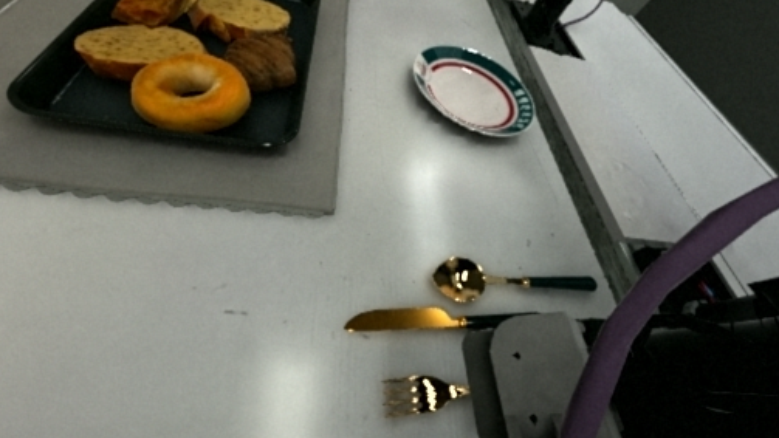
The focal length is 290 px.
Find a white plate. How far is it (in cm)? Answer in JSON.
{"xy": [457, 93], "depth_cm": 45.6}
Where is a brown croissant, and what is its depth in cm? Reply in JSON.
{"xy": [265, 51], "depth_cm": 33.5}
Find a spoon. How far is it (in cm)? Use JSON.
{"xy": [460, 282], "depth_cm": 29.3}
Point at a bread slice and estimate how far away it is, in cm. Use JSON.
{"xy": [234, 14], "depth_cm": 37.6}
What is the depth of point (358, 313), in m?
0.255
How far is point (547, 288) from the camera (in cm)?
31.8
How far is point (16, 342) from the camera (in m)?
0.192
